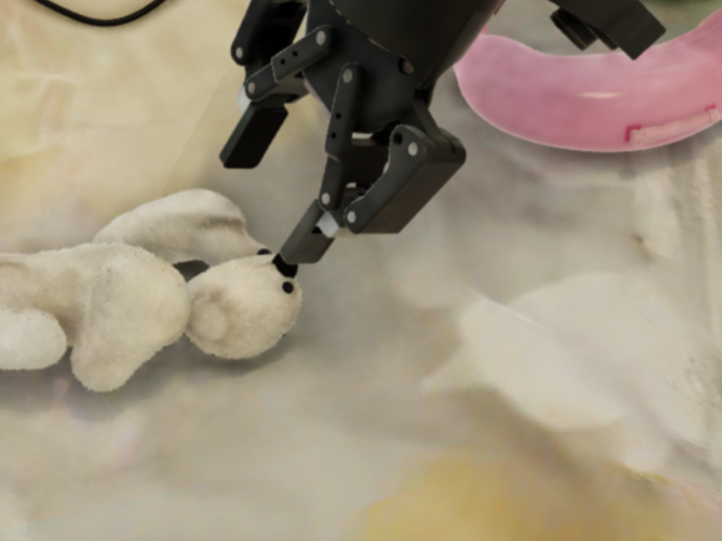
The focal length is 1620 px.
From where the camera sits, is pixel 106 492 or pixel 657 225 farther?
pixel 657 225

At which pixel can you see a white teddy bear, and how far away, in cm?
(66, 294), 77.3 cm

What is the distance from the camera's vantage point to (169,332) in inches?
30.21

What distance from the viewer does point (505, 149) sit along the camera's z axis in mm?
893

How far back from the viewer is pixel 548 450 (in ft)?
2.533

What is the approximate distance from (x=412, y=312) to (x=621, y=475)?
13.6 cm

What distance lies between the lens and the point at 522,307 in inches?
33.09

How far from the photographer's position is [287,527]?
757 mm

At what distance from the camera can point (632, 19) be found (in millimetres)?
709

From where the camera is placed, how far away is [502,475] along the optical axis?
76.6 centimetres

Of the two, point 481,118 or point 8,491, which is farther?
point 481,118

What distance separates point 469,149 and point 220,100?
14.2 centimetres

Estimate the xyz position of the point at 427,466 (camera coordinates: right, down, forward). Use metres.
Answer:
(0.032, 0.093, 0.766)

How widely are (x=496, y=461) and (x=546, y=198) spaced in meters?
0.170

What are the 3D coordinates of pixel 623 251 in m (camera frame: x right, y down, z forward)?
(0.139, -0.010, 0.856)

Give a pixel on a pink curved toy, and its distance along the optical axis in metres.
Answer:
(557, 94), 0.841 metres

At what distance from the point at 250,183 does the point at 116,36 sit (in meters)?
0.131

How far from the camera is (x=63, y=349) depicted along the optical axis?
76.4 centimetres

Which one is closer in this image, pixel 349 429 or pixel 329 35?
pixel 329 35
